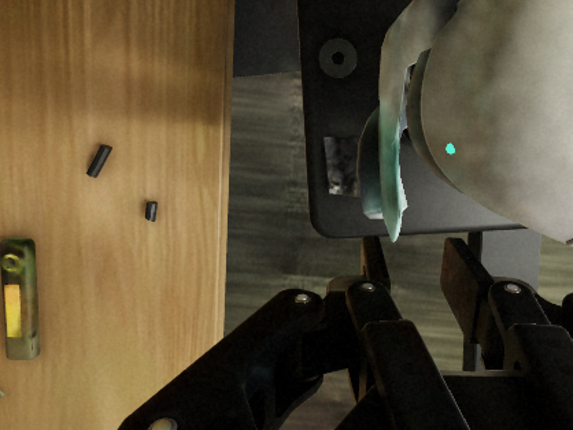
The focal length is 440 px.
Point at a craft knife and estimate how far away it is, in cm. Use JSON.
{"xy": [18, 344], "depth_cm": 38.1}
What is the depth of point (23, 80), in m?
0.358
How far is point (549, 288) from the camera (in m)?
1.163
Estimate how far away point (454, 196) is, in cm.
30.2
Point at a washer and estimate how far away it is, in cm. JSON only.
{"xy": [325, 51], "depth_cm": 28.0}
